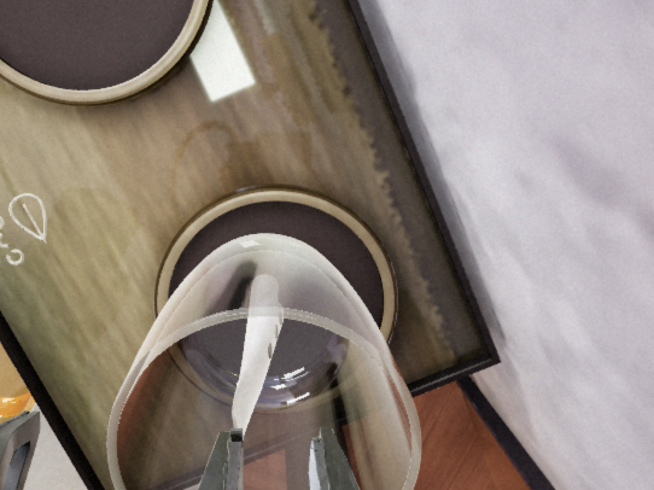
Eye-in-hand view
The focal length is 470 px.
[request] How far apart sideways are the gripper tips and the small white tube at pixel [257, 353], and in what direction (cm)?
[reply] 0.5 cm to the left
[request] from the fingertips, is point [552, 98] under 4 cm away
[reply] No
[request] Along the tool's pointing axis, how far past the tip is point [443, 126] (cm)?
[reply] 8.2 cm
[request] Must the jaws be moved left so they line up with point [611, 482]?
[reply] No
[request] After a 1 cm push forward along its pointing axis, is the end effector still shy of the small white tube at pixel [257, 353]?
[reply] Yes
